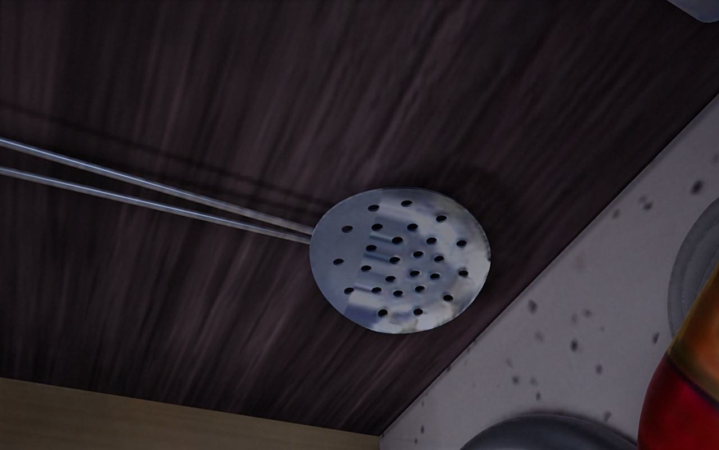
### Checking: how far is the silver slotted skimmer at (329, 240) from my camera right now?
160 millimeters

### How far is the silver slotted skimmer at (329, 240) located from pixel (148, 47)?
64 millimeters

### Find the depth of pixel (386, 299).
181 millimeters

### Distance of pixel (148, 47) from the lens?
130 millimeters

